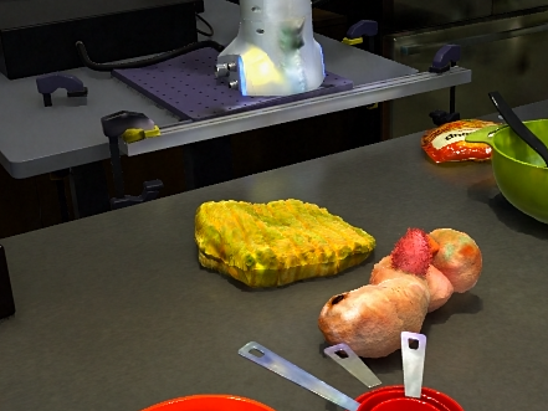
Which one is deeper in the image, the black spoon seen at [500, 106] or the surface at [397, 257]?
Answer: The black spoon seen at [500, 106].
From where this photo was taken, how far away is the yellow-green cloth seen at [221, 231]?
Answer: 0.982 metres.
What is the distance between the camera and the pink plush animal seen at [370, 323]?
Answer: 0.778 metres.
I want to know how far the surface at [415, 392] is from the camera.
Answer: 0.679 metres.
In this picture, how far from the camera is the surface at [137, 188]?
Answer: 2.901 metres.
